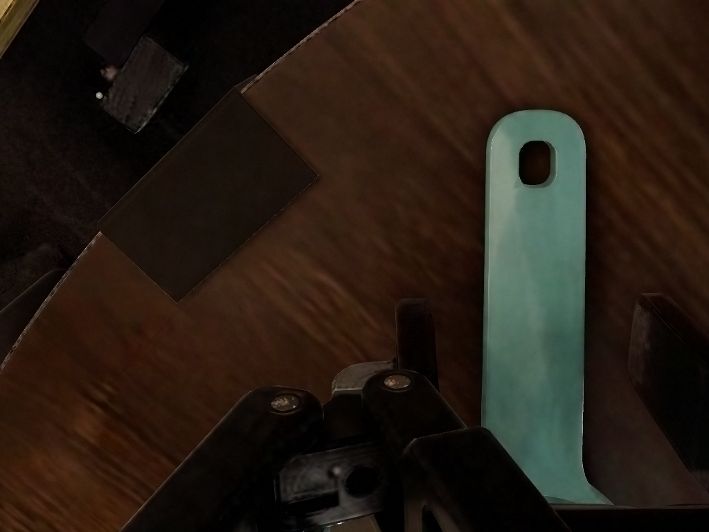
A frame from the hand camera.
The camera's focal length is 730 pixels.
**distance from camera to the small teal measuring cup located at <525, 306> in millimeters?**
161 millimeters

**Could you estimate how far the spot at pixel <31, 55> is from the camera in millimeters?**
1236 millimeters

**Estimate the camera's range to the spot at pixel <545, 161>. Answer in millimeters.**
167 millimeters

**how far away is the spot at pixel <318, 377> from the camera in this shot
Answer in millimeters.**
191 millimeters

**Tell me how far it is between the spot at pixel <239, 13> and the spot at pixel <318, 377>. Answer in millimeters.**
1107 millimeters

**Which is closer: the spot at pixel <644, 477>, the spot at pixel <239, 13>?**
The spot at pixel <644, 477>

